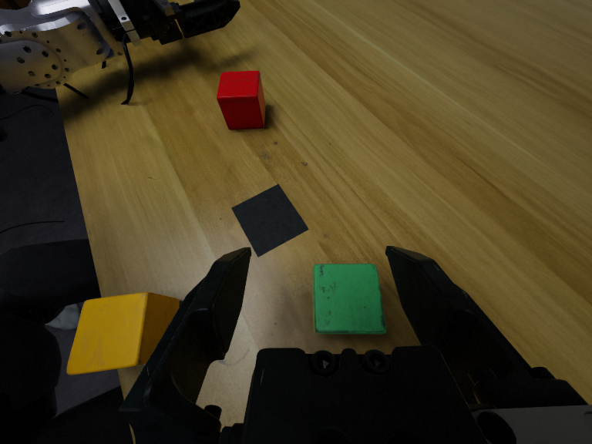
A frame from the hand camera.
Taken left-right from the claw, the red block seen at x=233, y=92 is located 0.076 metres left.
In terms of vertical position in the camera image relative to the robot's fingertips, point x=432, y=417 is further down.
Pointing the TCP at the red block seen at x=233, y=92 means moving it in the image up.
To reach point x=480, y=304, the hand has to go right.
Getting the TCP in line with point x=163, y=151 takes 0.160 metres left and 0.025 metres up.
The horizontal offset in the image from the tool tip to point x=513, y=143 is 0.206 metres right.
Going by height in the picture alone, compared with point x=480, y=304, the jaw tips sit higher.
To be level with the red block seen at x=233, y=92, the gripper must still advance 0.145 metres.
